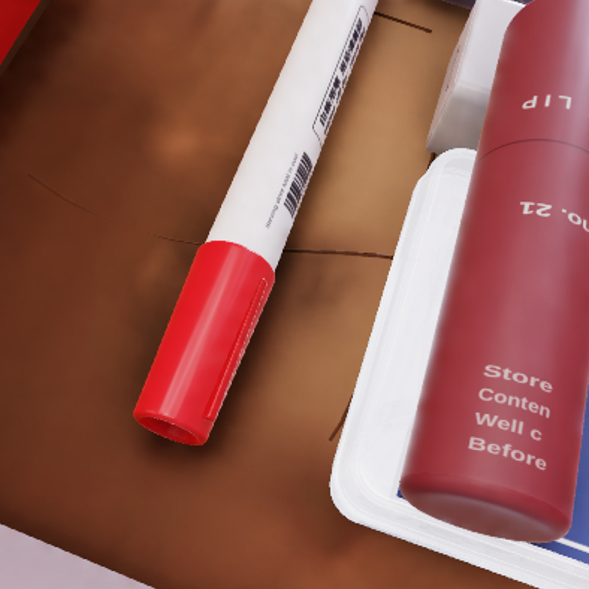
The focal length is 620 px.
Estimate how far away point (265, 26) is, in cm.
16.2
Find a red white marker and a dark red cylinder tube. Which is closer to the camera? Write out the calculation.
Red white marker: pixel (275, 195), depth ≈ 12.5 cm
Dark red cylinder tube: pixel (541, 193), depth ≈ 9.3 cm
Compare the depths: 9.3 < 12.5
Answer: dark red cylinder tube
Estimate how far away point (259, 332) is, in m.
0.130
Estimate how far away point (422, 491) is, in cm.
8.2
